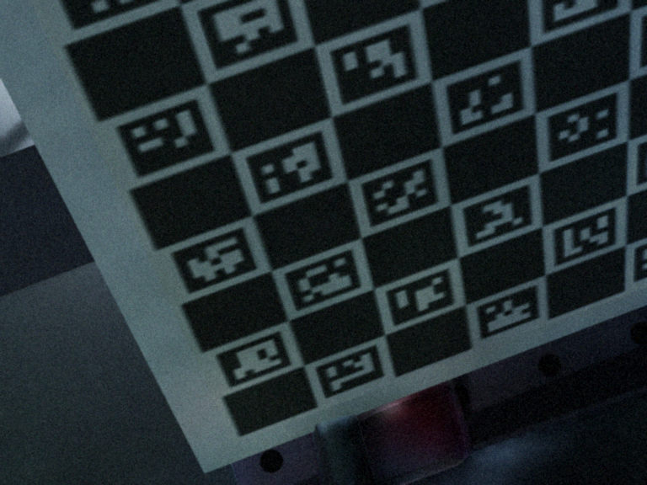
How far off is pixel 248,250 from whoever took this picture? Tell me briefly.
Estimated at 29.9 centimeters.
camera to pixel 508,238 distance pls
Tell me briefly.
Roughly 32.5 centimeters from the viewpoint.
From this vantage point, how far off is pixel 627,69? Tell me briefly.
The camera is 29.2 centimeters from pixel 627,69.
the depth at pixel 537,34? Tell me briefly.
27.5 centimeters, roughly.
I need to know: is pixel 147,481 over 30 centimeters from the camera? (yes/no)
yes
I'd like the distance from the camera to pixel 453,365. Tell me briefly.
Roughly 36.1 centimeters from the viewpoint.
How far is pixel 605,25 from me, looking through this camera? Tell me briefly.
It's roughly 27.9 centimeters from the lens.
